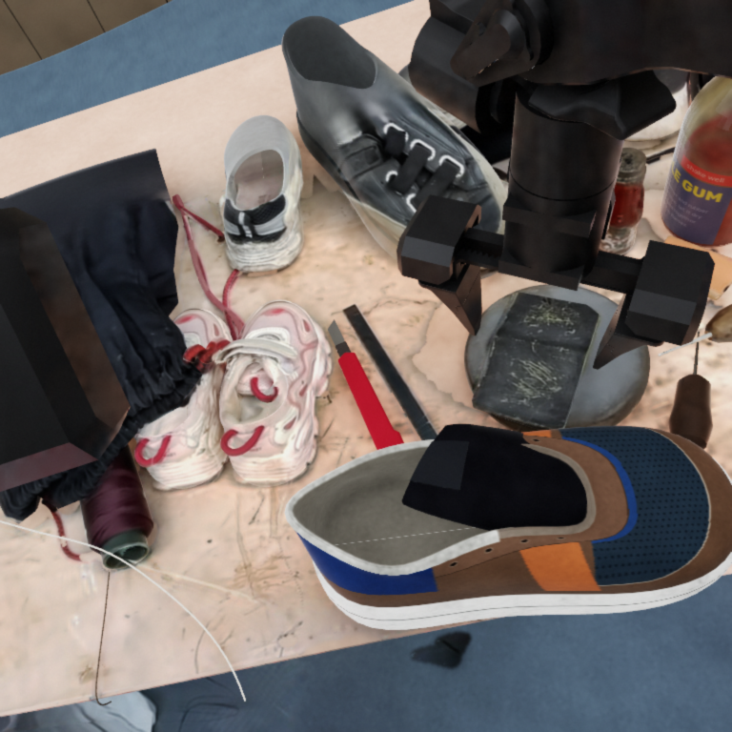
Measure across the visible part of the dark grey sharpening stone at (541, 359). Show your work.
True span ~ 7.0 cm
Edge pixels: (490, 343), (582, 373)
Apparent span = sqrt((582 - 490)**2 + (373 - 343)**2) = 97 px
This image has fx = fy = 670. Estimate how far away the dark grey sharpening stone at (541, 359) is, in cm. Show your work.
Depth = focal length * true span / apparent span = 670 * 7.0 / 97 = 48.4 cm
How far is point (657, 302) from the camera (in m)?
0.38
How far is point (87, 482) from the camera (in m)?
0.47
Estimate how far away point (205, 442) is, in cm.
50.2
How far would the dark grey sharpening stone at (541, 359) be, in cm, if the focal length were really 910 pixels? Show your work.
Depth = focal length * true span / apparent span = 910 * 7.0 / 97 = 65.7 cm
